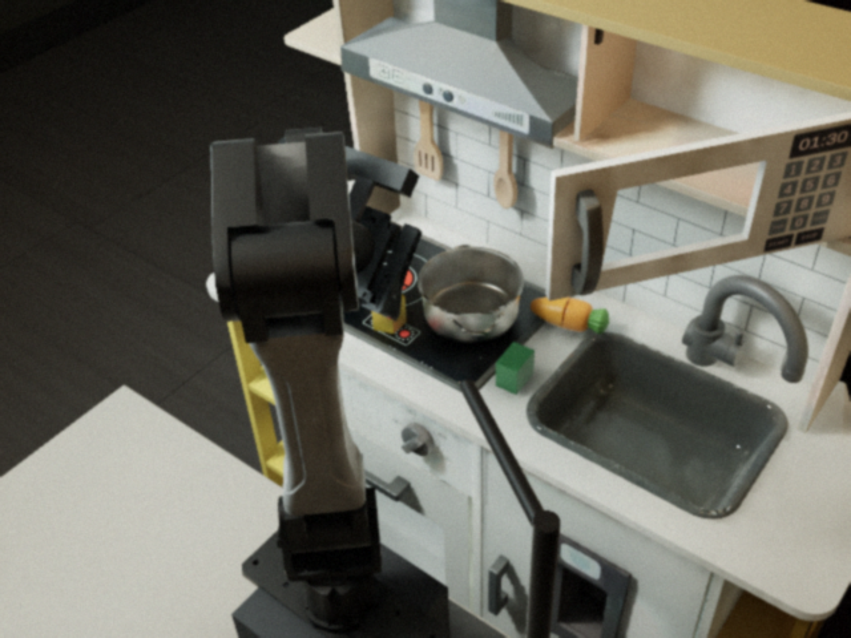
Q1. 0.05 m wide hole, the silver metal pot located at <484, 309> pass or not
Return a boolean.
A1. False

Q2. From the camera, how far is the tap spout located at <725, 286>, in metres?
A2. 1.008 m.

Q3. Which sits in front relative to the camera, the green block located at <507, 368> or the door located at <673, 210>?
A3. The door.

